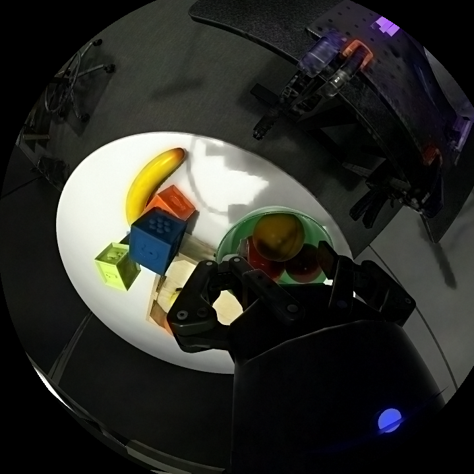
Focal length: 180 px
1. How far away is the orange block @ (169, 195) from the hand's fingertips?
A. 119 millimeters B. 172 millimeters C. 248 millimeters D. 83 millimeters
B
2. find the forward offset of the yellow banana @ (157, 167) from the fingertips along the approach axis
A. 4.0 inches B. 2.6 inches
B
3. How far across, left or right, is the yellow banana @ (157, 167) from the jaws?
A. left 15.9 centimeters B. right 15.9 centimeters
A
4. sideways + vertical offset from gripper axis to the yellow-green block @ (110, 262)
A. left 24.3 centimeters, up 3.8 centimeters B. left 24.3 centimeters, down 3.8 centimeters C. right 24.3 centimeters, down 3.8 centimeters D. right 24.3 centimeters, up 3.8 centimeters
B
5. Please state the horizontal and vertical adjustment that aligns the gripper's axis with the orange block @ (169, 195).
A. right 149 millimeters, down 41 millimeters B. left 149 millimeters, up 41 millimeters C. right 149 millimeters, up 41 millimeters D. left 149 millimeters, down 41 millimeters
B
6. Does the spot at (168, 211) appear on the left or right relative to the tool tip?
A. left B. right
A
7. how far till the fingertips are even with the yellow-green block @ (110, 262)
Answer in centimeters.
1.5 centimeters
